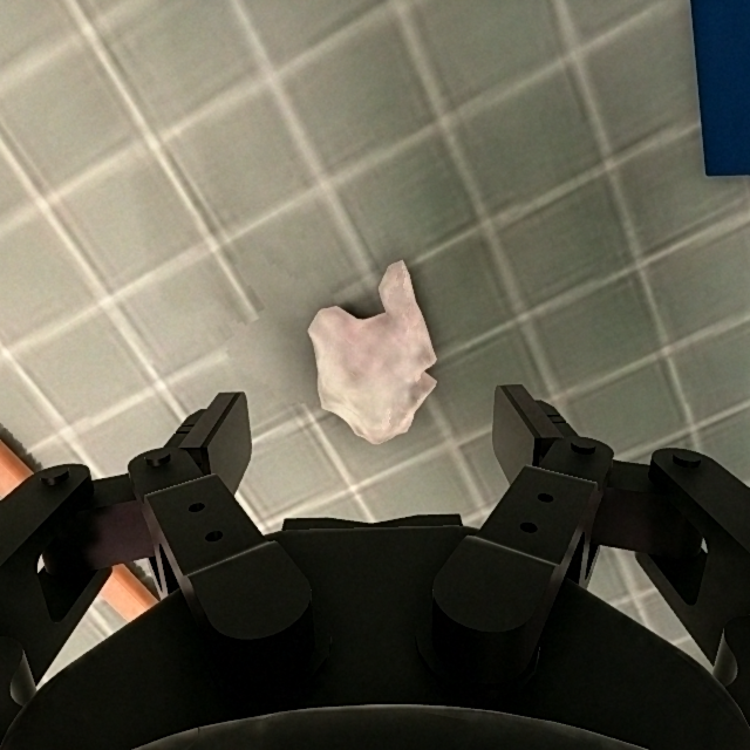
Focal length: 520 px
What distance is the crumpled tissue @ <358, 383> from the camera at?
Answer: Roughly 0.19 metres.
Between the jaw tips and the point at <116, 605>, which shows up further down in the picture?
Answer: The point at <116, 605>.
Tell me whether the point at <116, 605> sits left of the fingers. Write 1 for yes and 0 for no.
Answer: 1
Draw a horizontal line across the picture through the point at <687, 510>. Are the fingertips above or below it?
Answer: Above.
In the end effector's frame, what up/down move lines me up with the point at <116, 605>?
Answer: Down: 0.11 metres.
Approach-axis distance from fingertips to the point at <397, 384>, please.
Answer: 0.03 metres.
